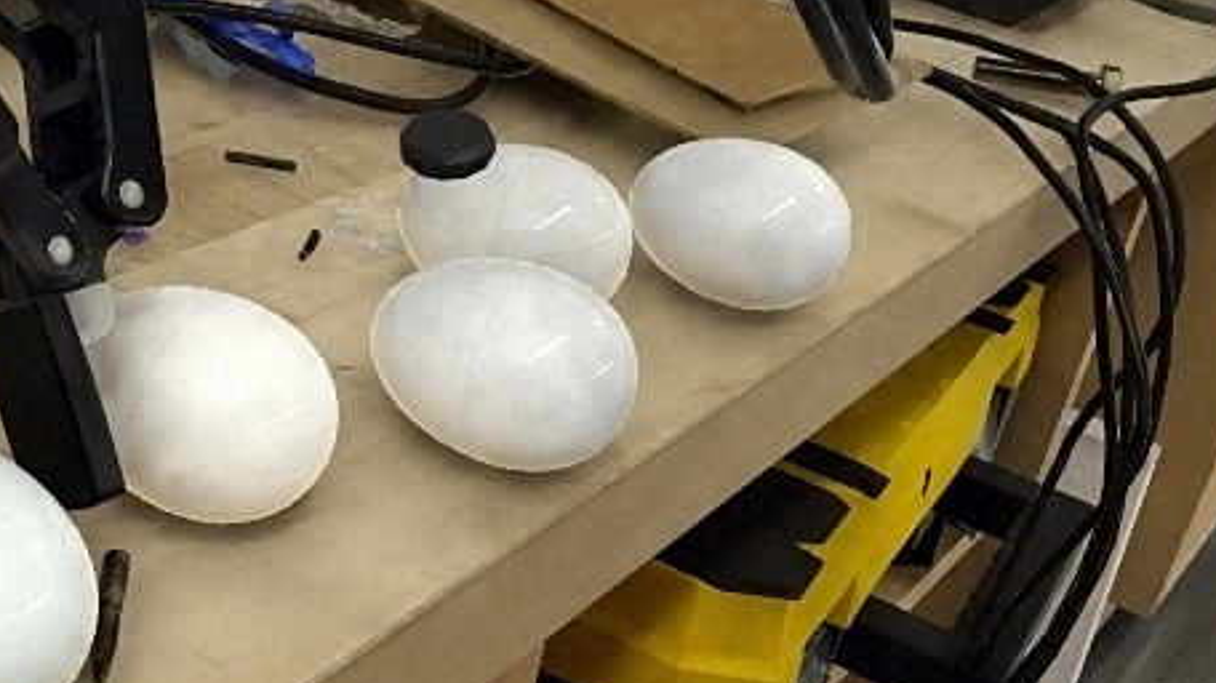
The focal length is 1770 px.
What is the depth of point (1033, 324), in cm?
95.2
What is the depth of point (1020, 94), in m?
0.706
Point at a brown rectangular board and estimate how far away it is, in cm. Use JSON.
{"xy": [748, 70], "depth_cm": 57.0}
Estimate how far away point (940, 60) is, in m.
0.731
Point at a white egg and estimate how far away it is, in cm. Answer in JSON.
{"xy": [537, 364], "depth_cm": 37.0}
